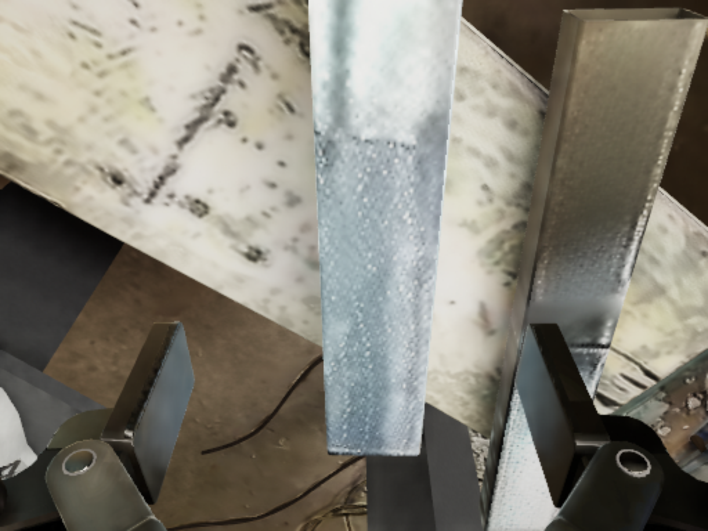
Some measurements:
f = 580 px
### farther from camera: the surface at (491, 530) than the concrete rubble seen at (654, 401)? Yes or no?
no

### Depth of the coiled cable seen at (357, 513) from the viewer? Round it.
133 cm

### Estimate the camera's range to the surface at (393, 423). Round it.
31 cm

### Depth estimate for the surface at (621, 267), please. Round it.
29 cm

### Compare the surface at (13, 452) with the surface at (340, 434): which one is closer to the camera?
the surface at (340, 434)

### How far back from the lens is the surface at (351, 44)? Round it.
21 cm

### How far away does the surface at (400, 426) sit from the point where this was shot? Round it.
32 cm

